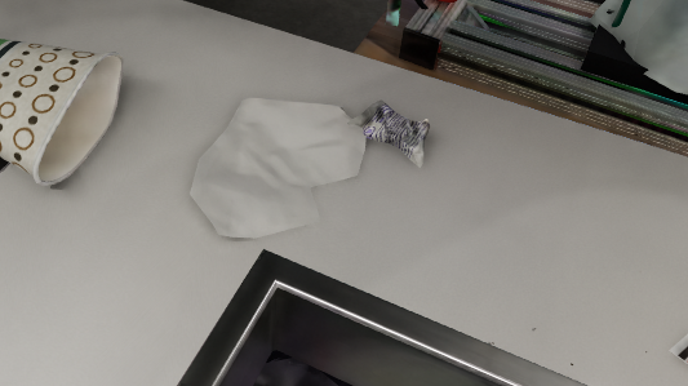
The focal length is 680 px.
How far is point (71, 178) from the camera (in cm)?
44.4
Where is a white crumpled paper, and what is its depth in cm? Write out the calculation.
Location: (267, 159)
Endpoints: (197, 162), (349, 177)
Size in the image = √((349 - 197)² + (177 - 162)²) = 153 px
Physical size ≈ 10.0 cm
Depth = focal length · physical size / size in the image = 680 · 10.0 / 153 = 44.4 cm
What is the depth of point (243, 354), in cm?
37.8
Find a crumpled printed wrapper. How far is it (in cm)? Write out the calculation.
Location: (403, 128)
Endpoints: (365, 110), (424, 144)
Size in the image = √((424 - 365)² + (144 - 110)²) = 68 px
Physical size ≈ 4.8 cm
Depth = focal length · physical size / size in the image = 680 · 4.8 / 68 = 48.0 cm
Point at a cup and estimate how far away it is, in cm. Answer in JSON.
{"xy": [27, 115], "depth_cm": 41.4}
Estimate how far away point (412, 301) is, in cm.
38.6
